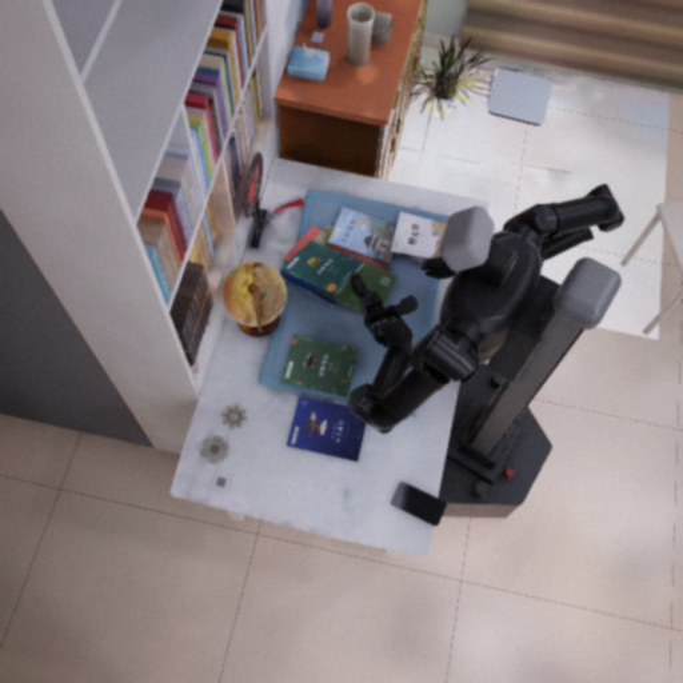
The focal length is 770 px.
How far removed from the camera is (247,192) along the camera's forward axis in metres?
2.376

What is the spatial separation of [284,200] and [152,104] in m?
1.097

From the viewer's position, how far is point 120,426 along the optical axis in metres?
2.905

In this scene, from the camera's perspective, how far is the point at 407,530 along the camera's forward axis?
2.260 m

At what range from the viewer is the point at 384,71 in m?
2.676

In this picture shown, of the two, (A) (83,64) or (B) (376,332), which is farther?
(B) (376,332)

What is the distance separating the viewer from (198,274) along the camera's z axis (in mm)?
2110

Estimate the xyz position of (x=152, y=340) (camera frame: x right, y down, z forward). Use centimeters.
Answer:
(-50.1, -0.2, 203.9)

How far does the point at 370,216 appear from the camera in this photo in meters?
2.685

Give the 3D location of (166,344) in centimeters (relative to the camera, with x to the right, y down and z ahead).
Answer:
(-46.7, 0.9, 204.4)

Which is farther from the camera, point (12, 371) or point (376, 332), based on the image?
point (12, 371)

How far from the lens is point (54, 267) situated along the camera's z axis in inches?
69.21

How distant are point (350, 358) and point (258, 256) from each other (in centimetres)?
49.5

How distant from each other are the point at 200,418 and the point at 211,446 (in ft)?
0.321

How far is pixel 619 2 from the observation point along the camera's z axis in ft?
11.606

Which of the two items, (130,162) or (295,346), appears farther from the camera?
(295,346)

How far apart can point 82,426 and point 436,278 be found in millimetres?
1533
